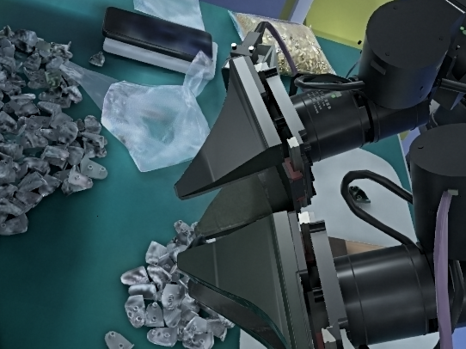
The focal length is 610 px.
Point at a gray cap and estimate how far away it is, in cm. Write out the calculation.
Position in the image: (9, 228)
Opposite edges: (0, 233), (28, 220)
Size in pixels = √((28 - 0)² + (233 - 220)²) = 31 px
Physical size ≈ 2.8 cm
Depth = focal length × physical size / size in pixels = 610 × 2.8 / 31 = 55.1 cm
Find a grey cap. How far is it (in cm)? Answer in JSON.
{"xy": [188, 331], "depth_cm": 55.3}
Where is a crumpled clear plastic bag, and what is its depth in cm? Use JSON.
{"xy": [135, 118], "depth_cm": 73.7}
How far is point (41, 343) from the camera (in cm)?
51.9
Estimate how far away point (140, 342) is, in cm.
54.9
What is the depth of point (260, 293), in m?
0.367
